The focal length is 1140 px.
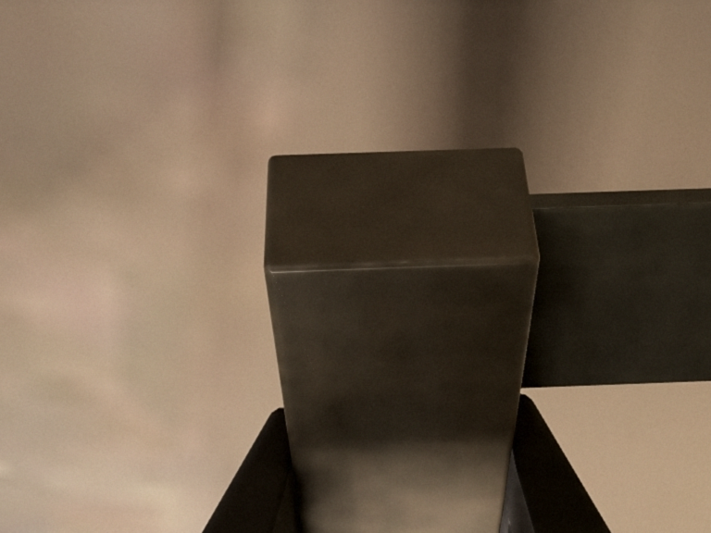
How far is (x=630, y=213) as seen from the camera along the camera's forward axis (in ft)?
0.333

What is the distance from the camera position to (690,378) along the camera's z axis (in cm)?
12.2

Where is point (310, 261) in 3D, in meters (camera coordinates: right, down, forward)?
(-0.004, 0.000, 0.097)

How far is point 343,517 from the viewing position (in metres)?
0.132

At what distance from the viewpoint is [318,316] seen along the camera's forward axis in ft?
0.336

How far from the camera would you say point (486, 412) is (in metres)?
0.115

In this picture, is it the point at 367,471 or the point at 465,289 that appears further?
the point at 367,471

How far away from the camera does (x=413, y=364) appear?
0.356 feet

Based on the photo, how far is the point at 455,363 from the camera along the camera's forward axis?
10.9 cm

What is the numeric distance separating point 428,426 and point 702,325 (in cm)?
3.0

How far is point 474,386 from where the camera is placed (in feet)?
0.366

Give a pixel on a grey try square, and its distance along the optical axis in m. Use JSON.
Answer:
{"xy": [409, 256], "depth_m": 0.097}

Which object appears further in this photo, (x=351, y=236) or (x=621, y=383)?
(x=621, y=383)

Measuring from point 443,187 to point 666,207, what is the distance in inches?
0.78

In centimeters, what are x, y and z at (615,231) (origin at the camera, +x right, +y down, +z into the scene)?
(2.4, -0.3, 10.3)

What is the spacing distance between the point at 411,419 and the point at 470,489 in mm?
17
